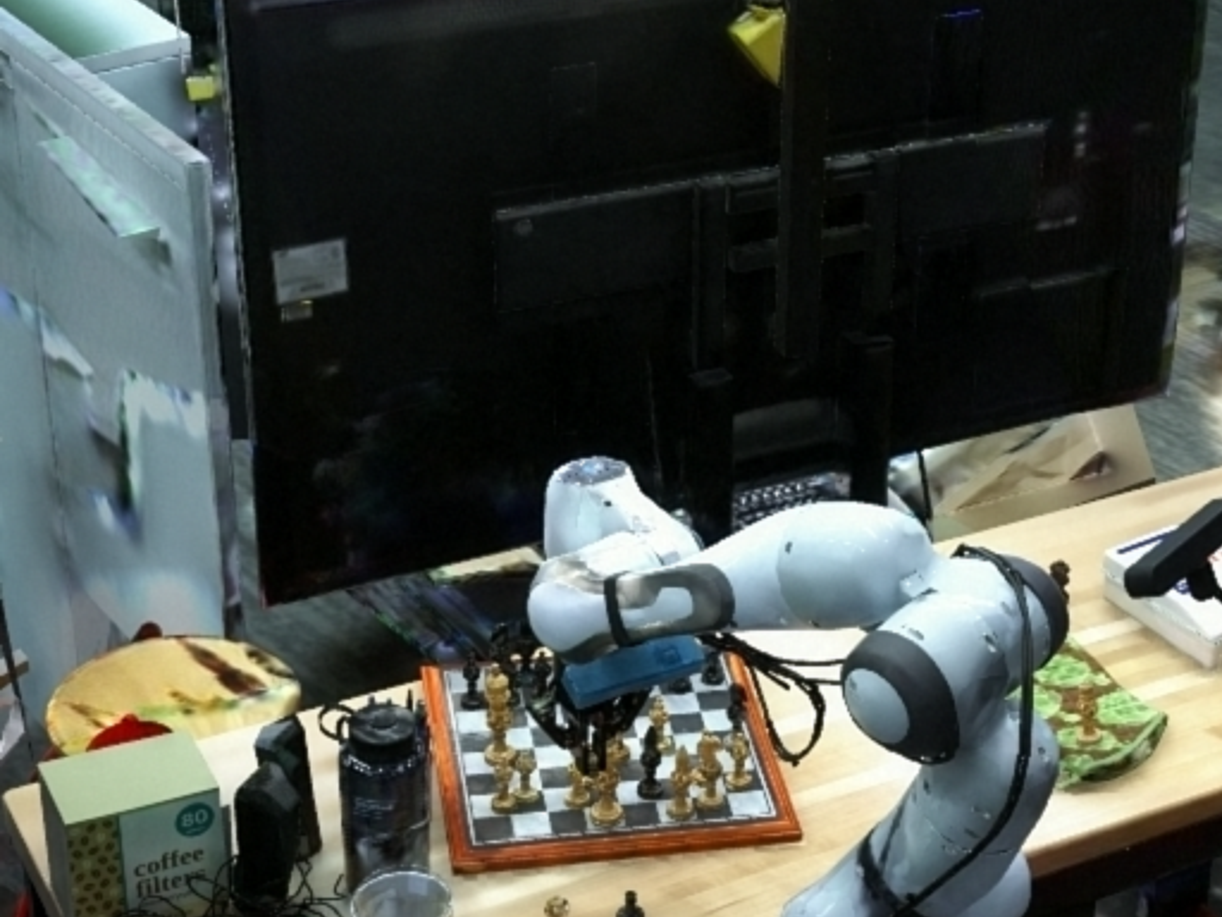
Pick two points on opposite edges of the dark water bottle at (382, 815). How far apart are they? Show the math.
Real span ≈ 8.9 cm
Edge pixels: (341, 816), (429, 814)
Span in pixels = √((429 − 341)² + (816 − 814)²) = 88 px
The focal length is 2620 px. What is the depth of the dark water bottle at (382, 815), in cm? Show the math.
Depth = focal length × real span / span in pixels = 2620 × 8.9 / 88 = 265.0 cm
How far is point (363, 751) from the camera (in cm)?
262.2
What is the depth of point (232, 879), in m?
2.703
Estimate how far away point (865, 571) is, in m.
2.164
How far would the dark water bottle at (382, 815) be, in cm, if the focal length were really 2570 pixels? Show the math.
Depth = focal length × real span / span in pixels = 2570 × 8.9 / 88 = 259.9 cm
